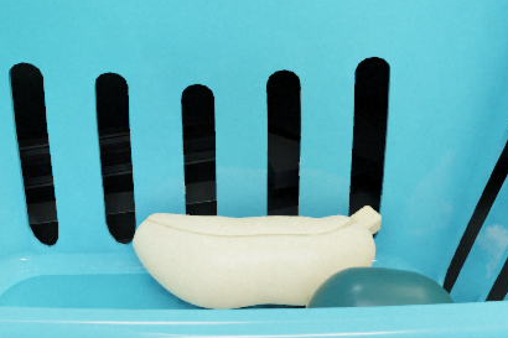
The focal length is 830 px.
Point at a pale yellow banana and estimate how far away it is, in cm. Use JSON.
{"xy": [219, 250], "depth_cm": 29.9}
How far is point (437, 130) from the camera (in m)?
0.305
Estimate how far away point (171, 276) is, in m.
0.304
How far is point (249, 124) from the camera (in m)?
0.316
